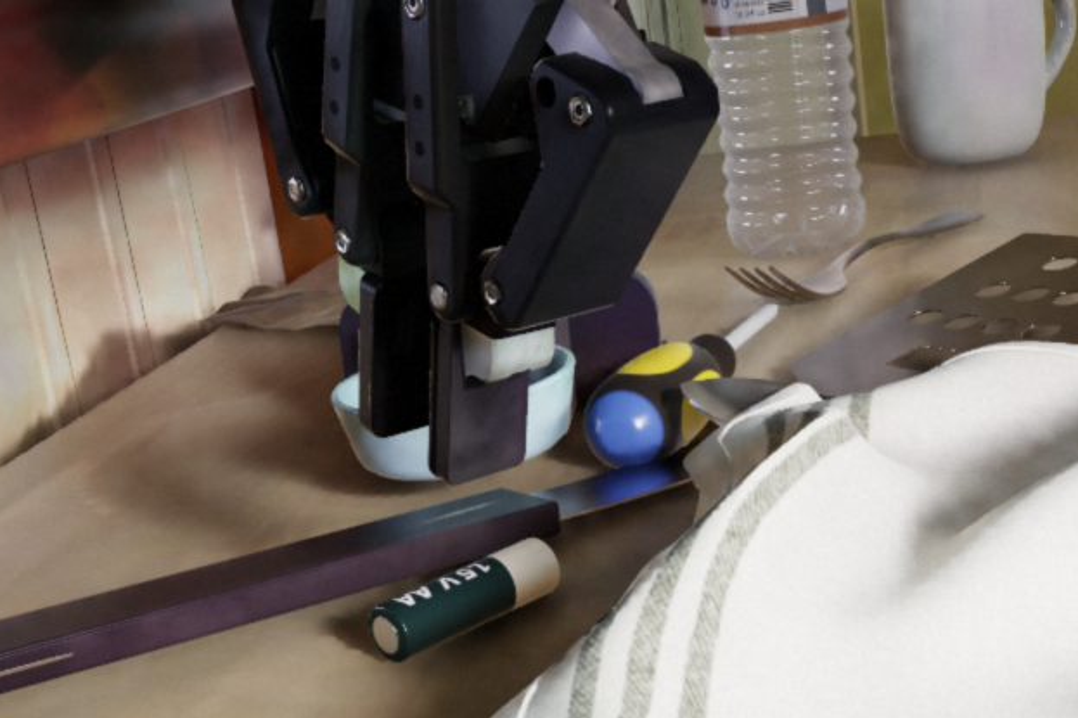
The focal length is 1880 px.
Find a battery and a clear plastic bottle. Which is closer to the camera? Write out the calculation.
Battery: at (469, 585), depth ≈ 43.5 cm
Clear plastic bottle: at (779, 184), depth ≈ 80.2 cm
Compare the depths: 43.5 < 80.2
Closer: battery
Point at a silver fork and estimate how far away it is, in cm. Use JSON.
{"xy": [831, 281], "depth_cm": 74.3}
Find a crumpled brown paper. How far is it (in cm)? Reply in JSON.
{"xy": [301, 301], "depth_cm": 85.1}
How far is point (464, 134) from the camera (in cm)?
36.5
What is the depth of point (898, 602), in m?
0.361
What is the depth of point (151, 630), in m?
0.430
